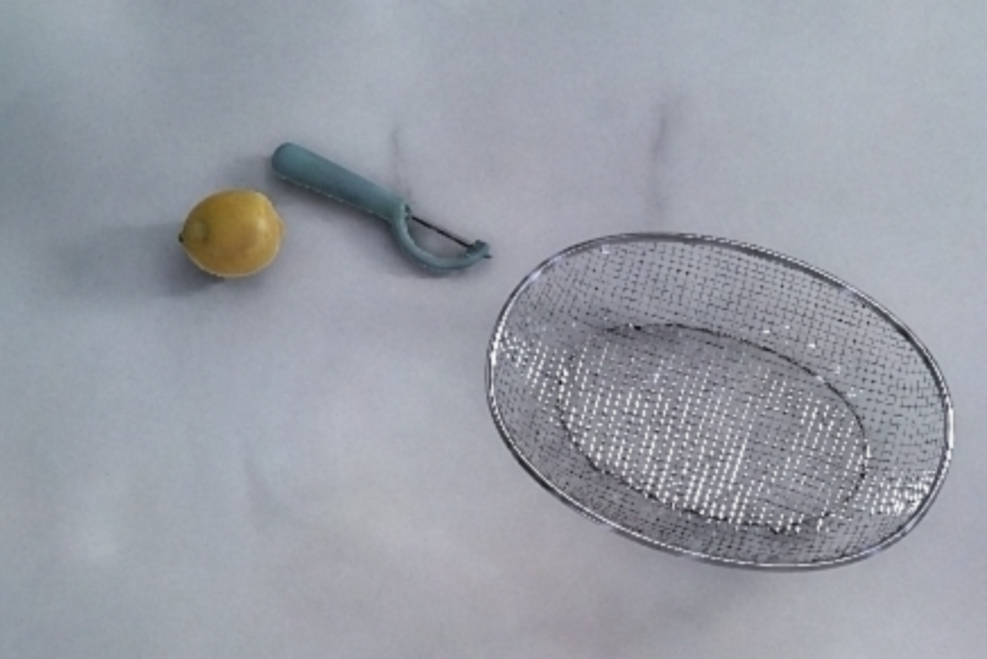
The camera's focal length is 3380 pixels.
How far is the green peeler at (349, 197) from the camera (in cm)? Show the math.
Actual span ≈ 15.8 cm
Edges: (272, 157), (475, 264)
Span in the image = sqrt((475 - 272)^2 + (264 - 157)^2) = 229 px
Distance = focal length * actual span / span in the image = 3380 * 15.8 / 229 = 233.2 cm
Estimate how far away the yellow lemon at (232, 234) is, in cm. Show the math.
Actual span ≈ 6.4 cm
Edges: (200, 267), (268, 199)
Span in the image = sqrt((268 - 200)^2 + (267 - 199)^2) = 96 px
Distance = focal length * actual span / span in the image = 3380 * 6.4 / 96 = 225.3 cm
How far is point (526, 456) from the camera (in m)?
2.185
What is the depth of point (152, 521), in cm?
224.5
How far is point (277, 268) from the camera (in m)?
2.292
